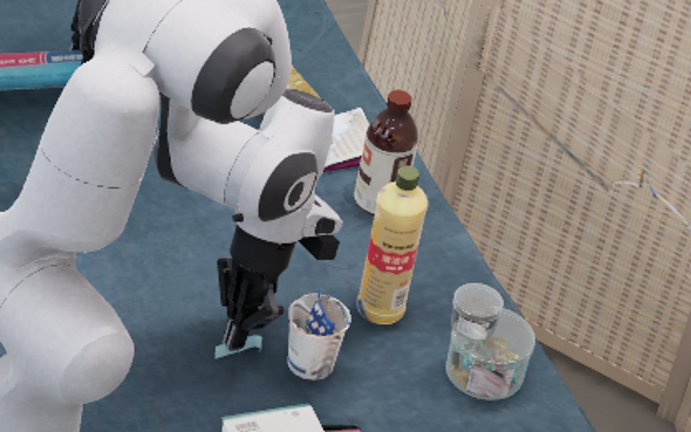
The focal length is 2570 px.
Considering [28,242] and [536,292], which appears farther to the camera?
[536,292]

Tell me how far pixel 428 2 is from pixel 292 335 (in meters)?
1.28

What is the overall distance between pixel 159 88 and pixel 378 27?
2016 millimetres

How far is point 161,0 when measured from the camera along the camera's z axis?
2585mm

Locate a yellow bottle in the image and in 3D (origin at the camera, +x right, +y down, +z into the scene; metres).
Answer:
[386, 292], at (0.052, 0.096, 3.228)

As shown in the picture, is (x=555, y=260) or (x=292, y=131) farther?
(x=555, y=260)

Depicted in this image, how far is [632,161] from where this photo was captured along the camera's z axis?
403.6 centimetres

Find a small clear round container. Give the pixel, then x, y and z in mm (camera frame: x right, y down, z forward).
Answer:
(488, 331), at (175, 143, 3163)

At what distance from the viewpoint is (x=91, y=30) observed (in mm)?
2606

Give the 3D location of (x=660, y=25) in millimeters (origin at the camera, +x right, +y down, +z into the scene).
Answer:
(474, -287, 3867)

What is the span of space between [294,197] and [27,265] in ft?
1.34

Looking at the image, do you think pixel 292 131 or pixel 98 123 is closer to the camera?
pixel 98 123

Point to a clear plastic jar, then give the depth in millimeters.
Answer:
[459,368], 3177 millimeters

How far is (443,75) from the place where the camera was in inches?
166.91

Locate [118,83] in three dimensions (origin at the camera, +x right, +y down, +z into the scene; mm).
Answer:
(-225, -131, 2548)

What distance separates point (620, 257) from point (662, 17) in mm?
472

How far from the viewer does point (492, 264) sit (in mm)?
4315

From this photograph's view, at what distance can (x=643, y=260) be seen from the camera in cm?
413.2

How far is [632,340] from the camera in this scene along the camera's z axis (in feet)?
13.90

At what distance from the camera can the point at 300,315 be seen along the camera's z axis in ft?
10.43
